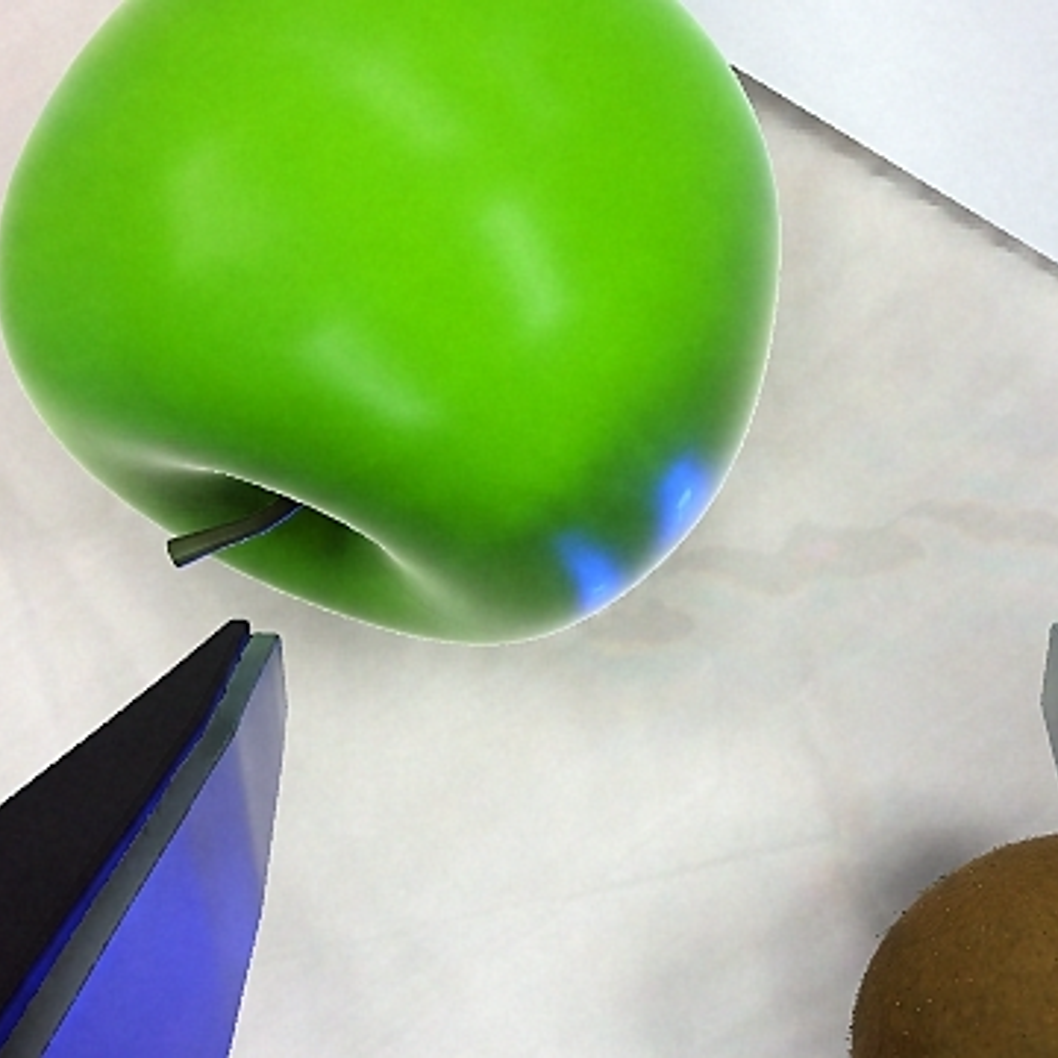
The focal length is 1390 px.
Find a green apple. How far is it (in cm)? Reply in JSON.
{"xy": [304, 333], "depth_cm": 11.4}
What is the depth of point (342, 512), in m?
0.124
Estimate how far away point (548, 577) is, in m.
0.131
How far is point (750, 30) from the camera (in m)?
0.190
